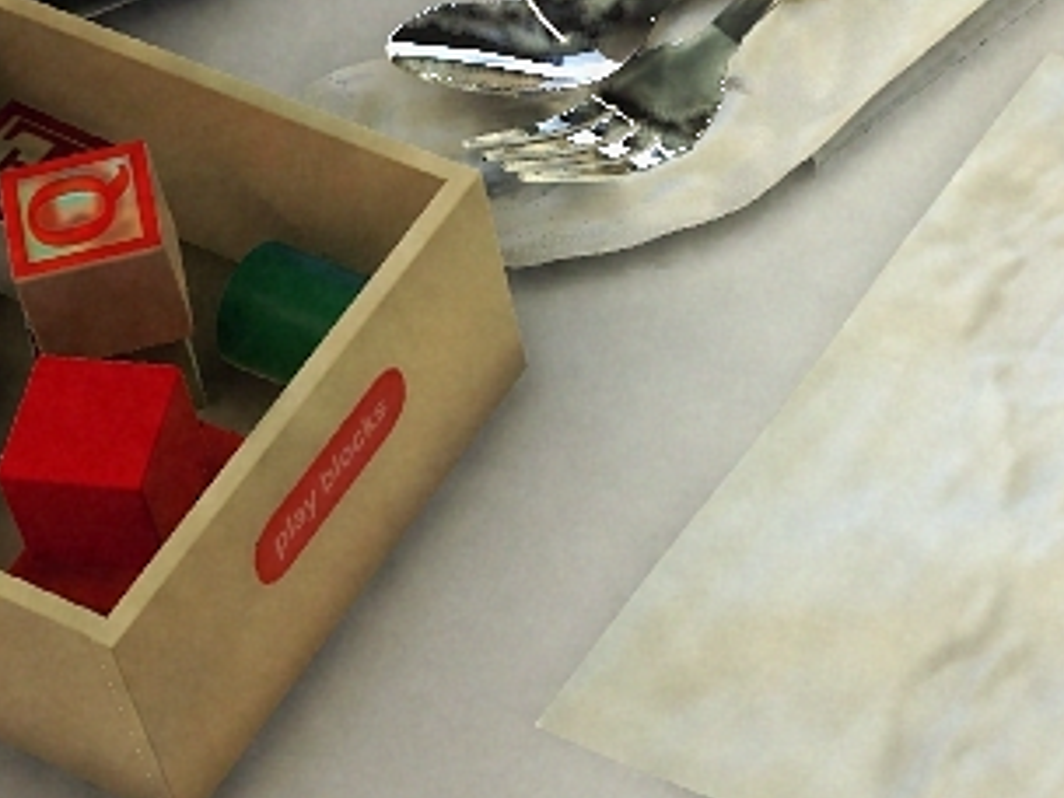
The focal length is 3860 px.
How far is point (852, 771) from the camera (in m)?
0.750
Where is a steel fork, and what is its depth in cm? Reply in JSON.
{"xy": [666, 75], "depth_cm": 86.0}
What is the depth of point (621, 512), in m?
0.796
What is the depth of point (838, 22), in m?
0.865
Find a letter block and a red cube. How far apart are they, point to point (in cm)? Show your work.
Letter block: at (103, 239), depth ~ 76.5 cm
Red cube: at (113, 484), depth ~ 72.9 cm
Difference across the image ~ 4.9 cm
Depth difference = 76.5 - 72.9 = 3.6 cm
Distance = sqrt(difference across the image**2 + depth difference**2) = sqrt(4.9**2 + 3.6**2) = 6.1 cm
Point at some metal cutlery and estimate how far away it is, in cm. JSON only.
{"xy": [530, 50], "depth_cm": 86.8}
